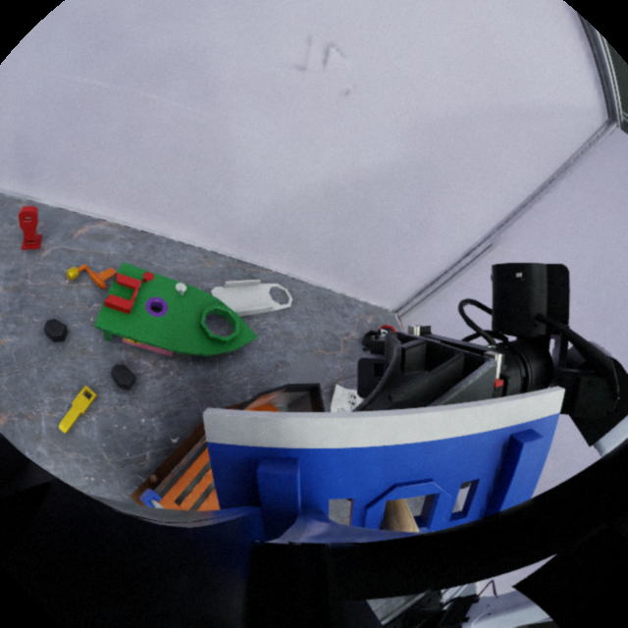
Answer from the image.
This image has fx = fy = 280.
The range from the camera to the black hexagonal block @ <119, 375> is twenty-seven centimetres.
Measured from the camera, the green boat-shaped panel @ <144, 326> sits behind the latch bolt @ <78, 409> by eight centimetres.
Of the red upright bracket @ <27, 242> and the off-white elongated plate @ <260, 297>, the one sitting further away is the off-white elongated plate.
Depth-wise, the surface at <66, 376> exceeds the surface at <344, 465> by seventeen centimetres.
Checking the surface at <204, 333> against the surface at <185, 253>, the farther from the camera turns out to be the surface at <185, 253>.
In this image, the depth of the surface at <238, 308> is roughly forty-seven centimetres.
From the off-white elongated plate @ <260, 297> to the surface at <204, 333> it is eighteen centimetres.
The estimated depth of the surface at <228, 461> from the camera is six centimetres.
